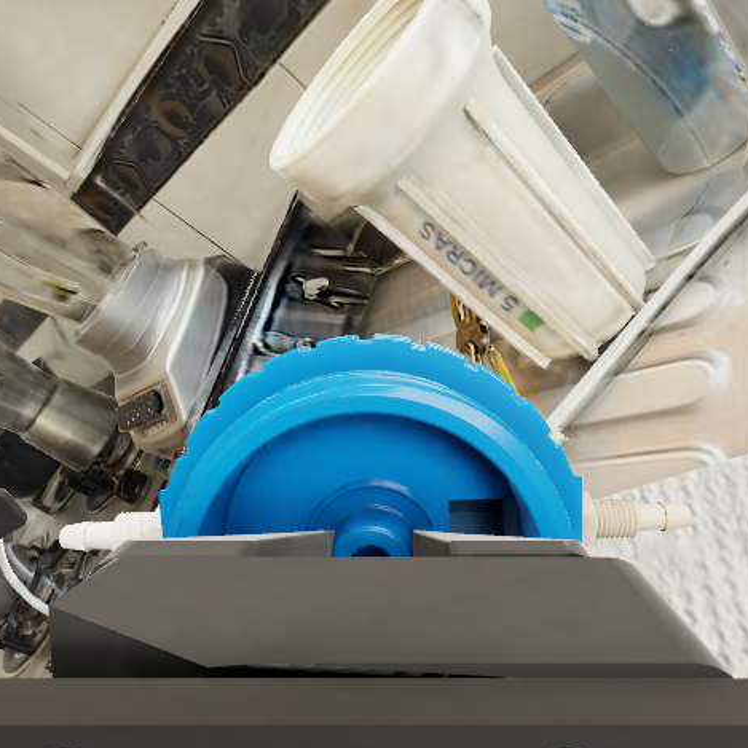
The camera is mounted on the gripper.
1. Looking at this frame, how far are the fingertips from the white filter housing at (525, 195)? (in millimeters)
177 mm.
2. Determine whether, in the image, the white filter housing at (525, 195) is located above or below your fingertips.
Above.
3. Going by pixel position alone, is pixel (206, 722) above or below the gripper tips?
Below.
